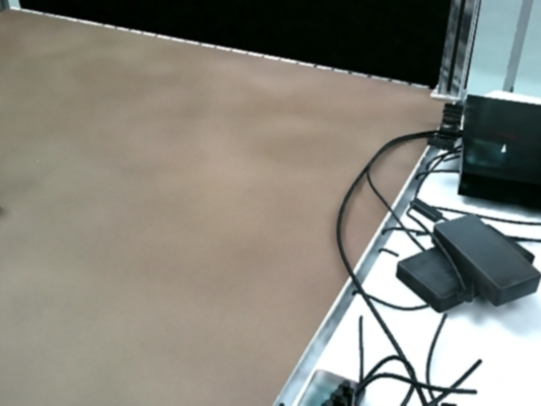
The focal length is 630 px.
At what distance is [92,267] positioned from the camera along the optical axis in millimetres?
835

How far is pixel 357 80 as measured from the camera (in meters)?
1.269

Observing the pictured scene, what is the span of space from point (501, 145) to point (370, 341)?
16.56 inches

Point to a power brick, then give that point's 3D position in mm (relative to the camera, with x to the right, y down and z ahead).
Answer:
(493, 267), at (262, 76, 750)

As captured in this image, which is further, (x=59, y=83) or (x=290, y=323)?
(x=59, y=83)

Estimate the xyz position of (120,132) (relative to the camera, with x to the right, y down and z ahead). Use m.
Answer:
(-0.266, -0.125, 1.121)

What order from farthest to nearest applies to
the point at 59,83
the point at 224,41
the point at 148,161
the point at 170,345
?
the point at 224,41 → the point at 59,83 → the point at 148,161 → the point at 170,345

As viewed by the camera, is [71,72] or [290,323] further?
[71,72]

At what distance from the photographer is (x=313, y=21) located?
4.462 feet

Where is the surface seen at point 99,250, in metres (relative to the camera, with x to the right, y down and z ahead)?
(-0.233, 0.065, 0.863)

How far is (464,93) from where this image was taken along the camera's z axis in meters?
1.197

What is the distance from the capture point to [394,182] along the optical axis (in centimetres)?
98.2

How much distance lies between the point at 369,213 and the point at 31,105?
2.294ft

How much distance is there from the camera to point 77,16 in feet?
5.402

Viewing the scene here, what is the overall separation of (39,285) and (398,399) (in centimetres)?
46.4

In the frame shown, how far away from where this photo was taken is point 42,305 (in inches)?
30.75

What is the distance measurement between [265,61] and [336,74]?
162 mm

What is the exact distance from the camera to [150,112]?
1.179 metres
